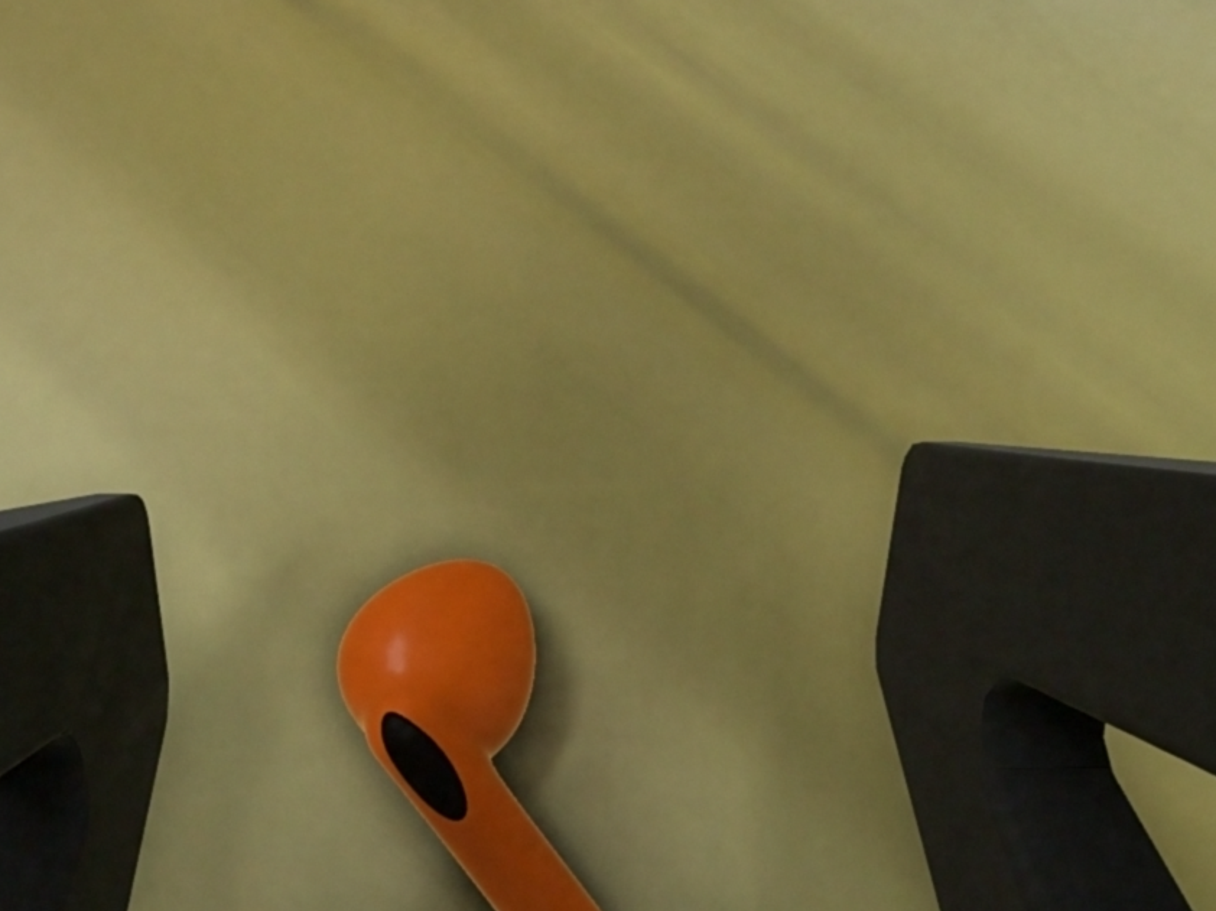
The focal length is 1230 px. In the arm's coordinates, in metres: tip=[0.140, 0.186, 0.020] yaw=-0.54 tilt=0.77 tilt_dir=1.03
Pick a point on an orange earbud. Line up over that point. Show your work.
Orange earbud: at (441, 721)
Where the gripper would land: (511, 661)
Error right in the picture ≈ -0.005 m
Error up in the picture ≈ -0.005 m
Picture right, in the arm's axes = (cos(yaw), sin(yaw)) = (cos(-0.54), sin(-0.54)) = (0.858, -0.514)
Picture up, in the arm's axes = (-sin(yaw), cos(yaw)) = (0.514, 0.858)
Move = error right * picture right + error up * picture up = -0.005 * (0.858, -0.514) + (-0.005) * (0.514, 0.858) = (-0.007, -0.002) m
Target = tip + move = (0.140, 0.186) + (-0.007, -0.002) = (0.133, 0.184) m
Distance to move = sqrt((-0.007)^2 + (-0.002)^2) = 0.007 m
Lined up already (within 0.02 m)? 0.007 < 0.02, so yes
